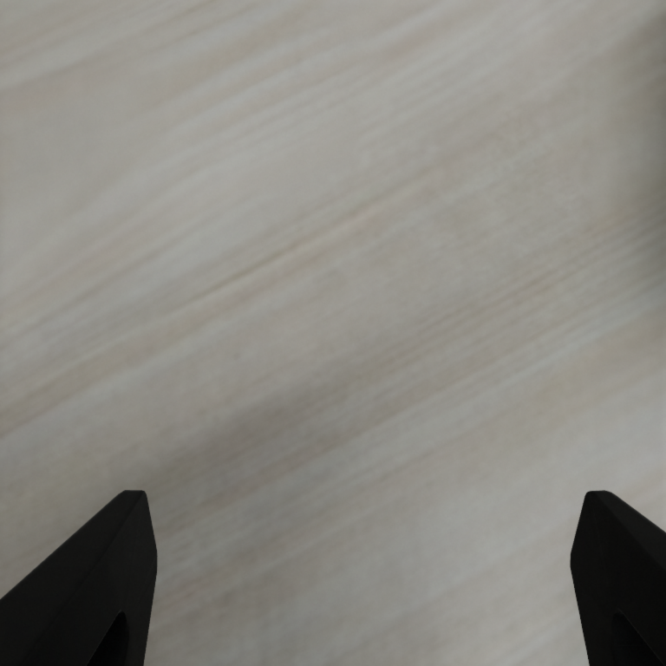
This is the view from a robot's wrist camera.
tcp to the point at column 558, row 55 along the approach axis, how far
(Unit: centimeters) Reply in plain English. I'd say 11.4 cm.
Which lies nearer to the arm's fingertips, the point at column 160, row 250 or the point at column 172, row 83? Reply in plain English. Closer one's the point at column 160, row 250.
Estimate how far the point at column 558, row 55 sits to the left or right of the gripper tips. (Unit: centimeters) Reply in plain English. 5.0 cm right, approximately.
